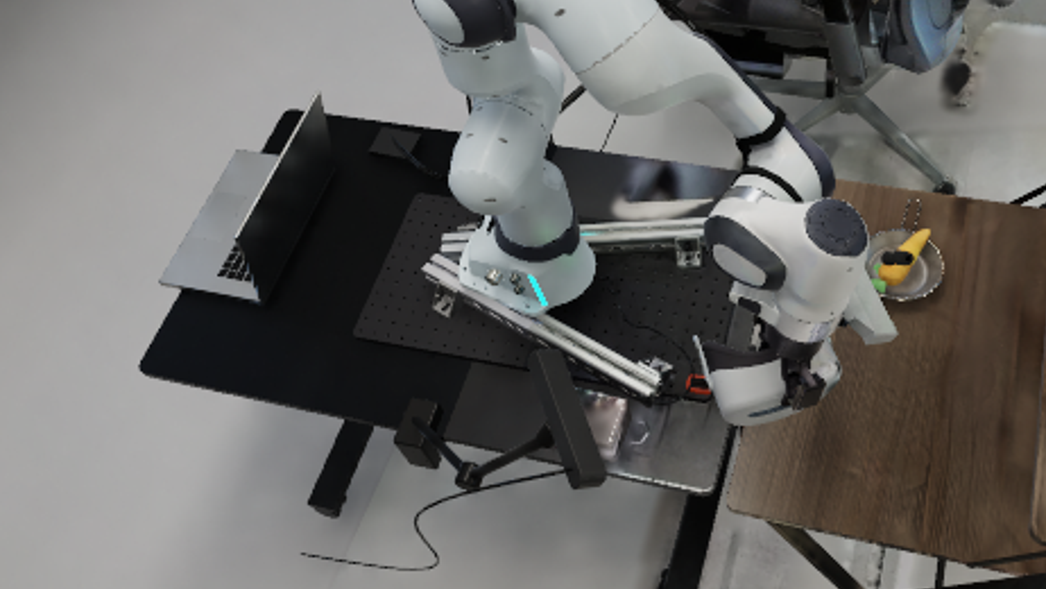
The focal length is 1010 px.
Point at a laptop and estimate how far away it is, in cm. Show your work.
Location: (259, 232)
Opposite edges: (210, 294), (323, 104)
Span in pixels = √((323 - 210)² + (294 - 104)²) = 221 px
True span ≈ 38.5 cm
Distance = focal length × true span / span in pixels = 1010 × 38.5 / 221 = 176.0 cm
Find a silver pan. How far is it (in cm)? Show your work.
Location: (927, 261)
Opposite edges: (893, 298), (941, 255)
Span in pixels = √((941 - 893)² + (298 - 255)²) = 64 px
True span ≈ 10.5 cm
Distance = focal length × true span / span in pixels = 1010 × 10.5 / 64 = 165.7 cm
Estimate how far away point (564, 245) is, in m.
1.517
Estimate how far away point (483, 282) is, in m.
1.635
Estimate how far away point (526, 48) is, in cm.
122.2
